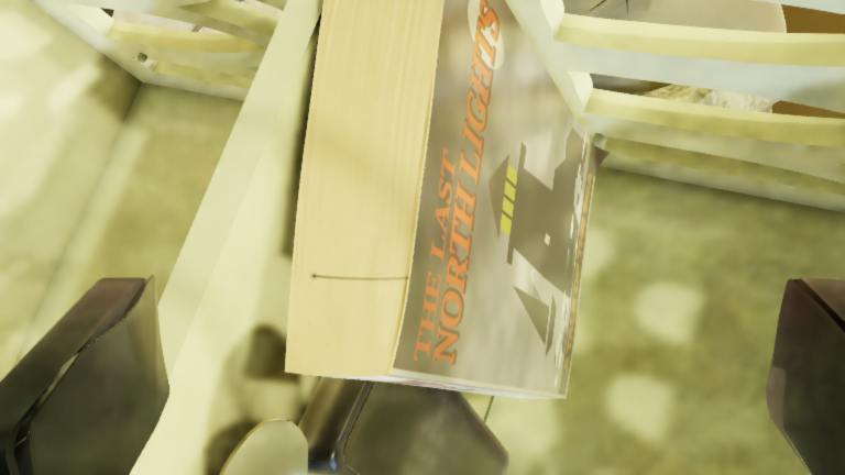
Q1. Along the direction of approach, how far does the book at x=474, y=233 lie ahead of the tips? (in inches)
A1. 3.3in.

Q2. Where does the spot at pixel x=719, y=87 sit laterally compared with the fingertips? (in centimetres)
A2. About 10.0cm right.

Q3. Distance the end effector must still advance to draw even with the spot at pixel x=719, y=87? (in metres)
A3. 0.176m or so.

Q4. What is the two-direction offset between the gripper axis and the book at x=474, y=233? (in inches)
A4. Move 0.3in right and 0.9in down.

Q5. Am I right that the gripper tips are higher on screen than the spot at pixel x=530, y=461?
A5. Yes.

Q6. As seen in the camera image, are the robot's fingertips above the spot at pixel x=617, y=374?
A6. Yes.

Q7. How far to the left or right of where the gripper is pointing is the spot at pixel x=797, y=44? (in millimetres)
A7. Just about 115mm right.

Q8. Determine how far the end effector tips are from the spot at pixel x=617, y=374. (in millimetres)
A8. It measures 262mm.

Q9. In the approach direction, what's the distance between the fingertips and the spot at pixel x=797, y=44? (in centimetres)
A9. Roughly 15.4cm.

